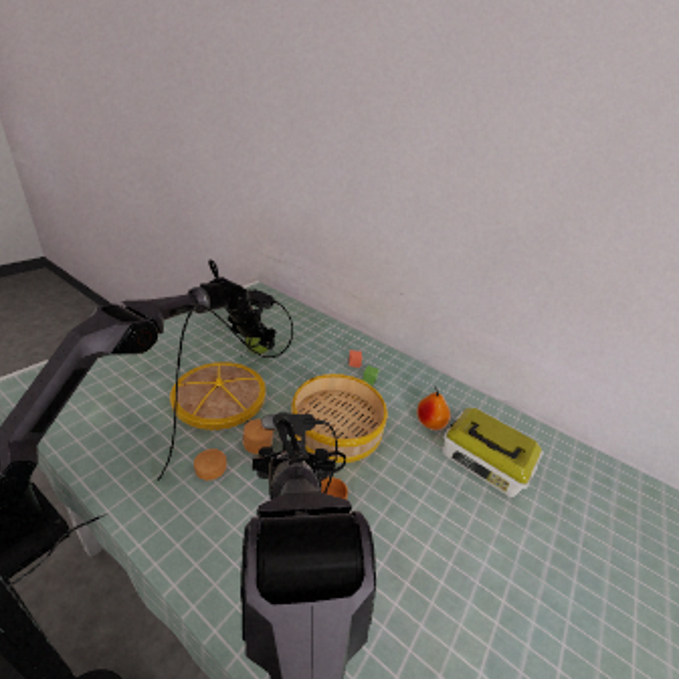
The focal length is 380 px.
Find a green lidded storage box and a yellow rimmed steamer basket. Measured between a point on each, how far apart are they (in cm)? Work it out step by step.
Green lidded storage box: pixel (518, 463), depth ≈ 77.1 cm
Yellow rimmed steamer basket: pixel (356, 447), depth ≈ 80.1 cm
Difference in the image plane ≈ 32.6 cm
Depth difference = 80.1 - 77.1 = 3.0 cm
Straight-line distance = √(difference in the image plane² + depth difference²) = √(32.6² + 3.0²) = 32.7 cm
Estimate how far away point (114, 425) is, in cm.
82.0
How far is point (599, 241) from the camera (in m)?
0.792
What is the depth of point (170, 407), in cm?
88.3
